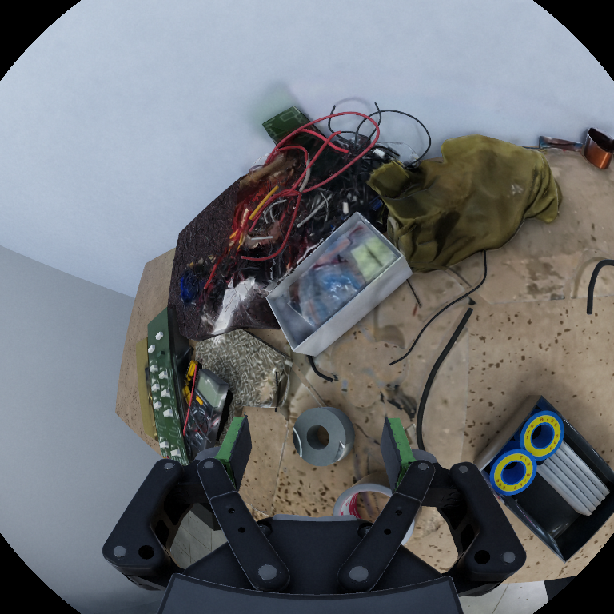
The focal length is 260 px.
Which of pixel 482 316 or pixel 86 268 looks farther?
pixel 86 268

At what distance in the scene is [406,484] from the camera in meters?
0.082

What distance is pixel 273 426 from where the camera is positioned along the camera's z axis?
0.385 metres

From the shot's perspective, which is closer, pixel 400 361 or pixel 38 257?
pixel 400 361

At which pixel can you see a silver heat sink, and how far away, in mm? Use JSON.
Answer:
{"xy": [551, 469], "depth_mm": 146}

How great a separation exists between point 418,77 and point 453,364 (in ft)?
1.197

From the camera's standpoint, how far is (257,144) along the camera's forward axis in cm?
38.2

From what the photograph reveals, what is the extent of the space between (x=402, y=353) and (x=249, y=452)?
23.6 cm

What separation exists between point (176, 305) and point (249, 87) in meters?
0.513

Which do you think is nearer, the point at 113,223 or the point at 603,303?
the point at 603,303

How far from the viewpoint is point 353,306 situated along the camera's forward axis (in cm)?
31.9

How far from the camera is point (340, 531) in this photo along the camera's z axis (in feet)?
0.218

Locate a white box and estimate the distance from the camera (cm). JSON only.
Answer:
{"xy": [396, 271], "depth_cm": 30.4}

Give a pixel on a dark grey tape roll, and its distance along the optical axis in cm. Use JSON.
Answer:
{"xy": [310, 444], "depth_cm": 31.4}

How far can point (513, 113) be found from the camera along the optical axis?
0.218 metres

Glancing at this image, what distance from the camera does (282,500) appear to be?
334 mm

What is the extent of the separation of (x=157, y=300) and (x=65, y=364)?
122.4 centimetres

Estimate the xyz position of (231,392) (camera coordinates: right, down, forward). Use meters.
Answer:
(-0.135, 0.154, 0.440)

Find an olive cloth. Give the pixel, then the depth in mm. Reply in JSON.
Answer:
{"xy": [462, 189], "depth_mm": 257}

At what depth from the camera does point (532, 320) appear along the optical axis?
22.6 cm

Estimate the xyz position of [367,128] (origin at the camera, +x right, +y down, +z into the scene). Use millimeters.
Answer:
(92, -271, 328)

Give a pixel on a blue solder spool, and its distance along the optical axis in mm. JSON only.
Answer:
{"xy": [499, 476], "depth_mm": 167}
